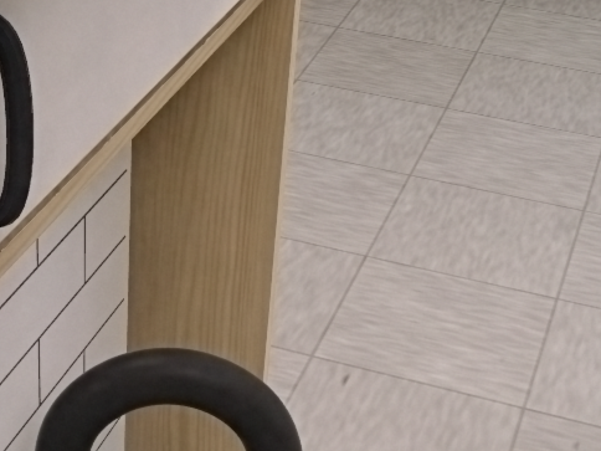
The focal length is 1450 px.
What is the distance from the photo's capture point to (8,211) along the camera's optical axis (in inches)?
15.40

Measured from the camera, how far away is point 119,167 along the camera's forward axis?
0.69 m

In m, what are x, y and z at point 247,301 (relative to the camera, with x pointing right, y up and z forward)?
(-0.026, -0.038, 0.721)

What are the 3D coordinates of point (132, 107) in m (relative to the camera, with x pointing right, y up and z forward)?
(-0.059, 0.041, 0.506)

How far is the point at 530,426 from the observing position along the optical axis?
199.0 cm

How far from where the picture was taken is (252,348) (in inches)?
28.88

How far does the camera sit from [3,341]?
597 mm

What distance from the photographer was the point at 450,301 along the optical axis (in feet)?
7.38

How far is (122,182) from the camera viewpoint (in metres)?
0.70

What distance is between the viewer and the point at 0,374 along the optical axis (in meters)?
0.60

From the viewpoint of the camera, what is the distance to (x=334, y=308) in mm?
2205

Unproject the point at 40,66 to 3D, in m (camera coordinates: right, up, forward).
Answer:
(-0.076, 0.047, 0.423)

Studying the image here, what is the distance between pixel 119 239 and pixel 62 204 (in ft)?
0.82
